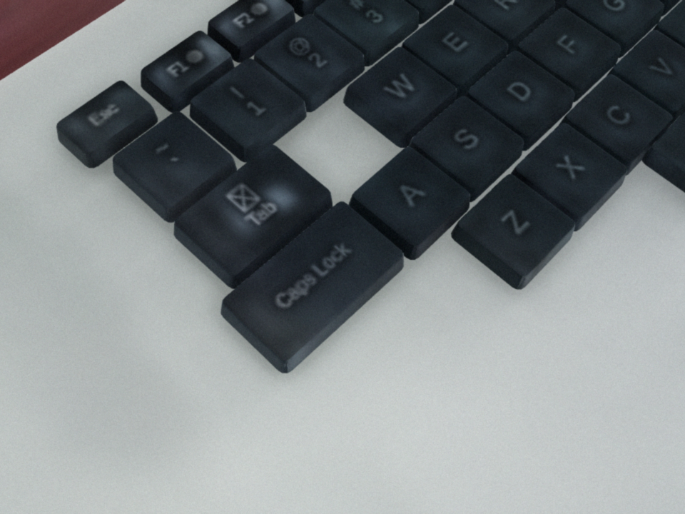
> Depth estimate for the point at (673, 183), please.
1. 7.6 cm 2. 16.2 cm 3. 3.6 cm 4. 34.2 cm
2
> How far is the point at (596, 76) from where the picture was taken?
1. 124.4 cm 2. 17.1 cm 3. 64.2 cm 4. 33.1 cm
2
> Let me check the distance from the point at (596, 76) to the point at (335, 53).
1. 5.2 cm 2. 3.7 cm 3. 2.6 cm 4. 1.9 cm
1
